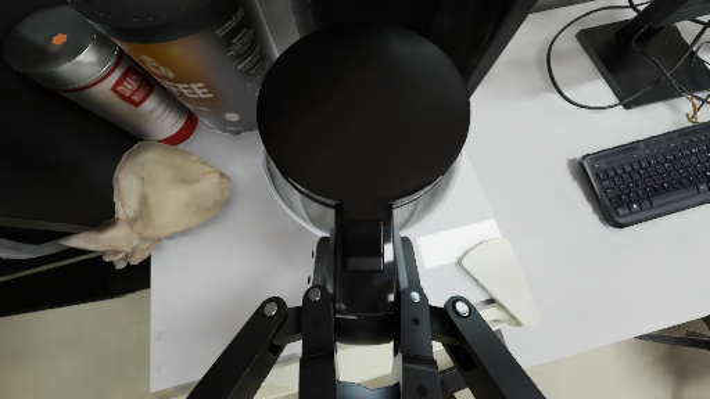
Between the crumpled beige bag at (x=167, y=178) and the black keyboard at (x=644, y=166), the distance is 84.0 centimeters.
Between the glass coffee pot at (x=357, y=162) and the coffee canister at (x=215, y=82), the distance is 24.9 centimeters.
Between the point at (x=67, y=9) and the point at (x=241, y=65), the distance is 17.6 centimeters.
